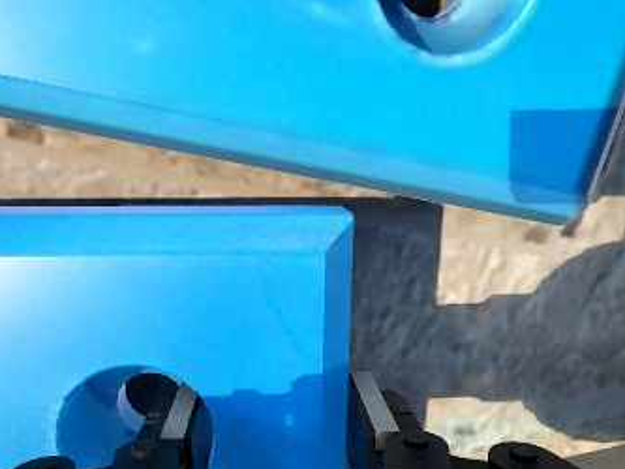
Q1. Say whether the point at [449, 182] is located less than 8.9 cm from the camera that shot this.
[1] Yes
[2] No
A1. 2

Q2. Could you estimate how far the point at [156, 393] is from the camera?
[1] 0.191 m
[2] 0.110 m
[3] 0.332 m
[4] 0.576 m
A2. 1

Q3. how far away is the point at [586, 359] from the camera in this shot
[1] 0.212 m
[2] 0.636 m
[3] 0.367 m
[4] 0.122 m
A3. 1

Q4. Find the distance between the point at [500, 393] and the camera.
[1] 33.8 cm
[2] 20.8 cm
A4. 2

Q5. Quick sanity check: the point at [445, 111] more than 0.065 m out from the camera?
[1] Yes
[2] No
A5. 1

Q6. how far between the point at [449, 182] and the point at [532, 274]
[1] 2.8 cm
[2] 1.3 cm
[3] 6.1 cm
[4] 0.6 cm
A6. 3

